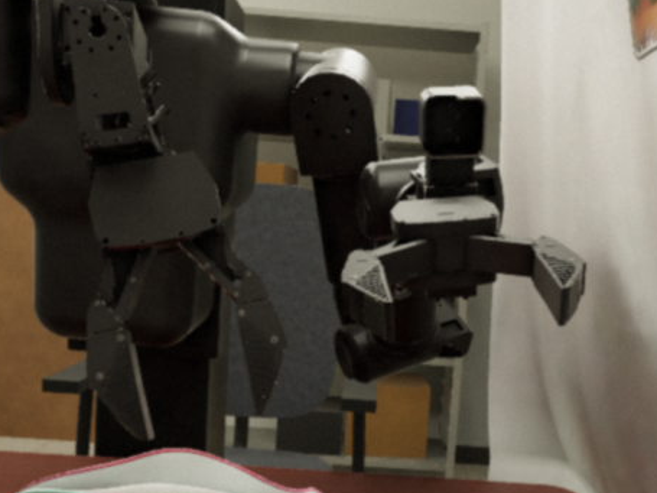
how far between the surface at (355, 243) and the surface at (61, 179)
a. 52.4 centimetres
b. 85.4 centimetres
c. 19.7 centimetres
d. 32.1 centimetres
d. 32.1 centimetres
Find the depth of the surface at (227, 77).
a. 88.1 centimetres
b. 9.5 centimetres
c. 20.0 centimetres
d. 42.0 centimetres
a. 88.1 centimetres
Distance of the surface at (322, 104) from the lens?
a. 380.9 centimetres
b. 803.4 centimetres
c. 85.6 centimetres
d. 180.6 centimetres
c. 85.6 centimetres
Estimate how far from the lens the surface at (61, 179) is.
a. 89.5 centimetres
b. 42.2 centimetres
a. 89.5 centimetres
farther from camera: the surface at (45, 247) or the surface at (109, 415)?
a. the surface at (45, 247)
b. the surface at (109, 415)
b. the surface at (109, 415)
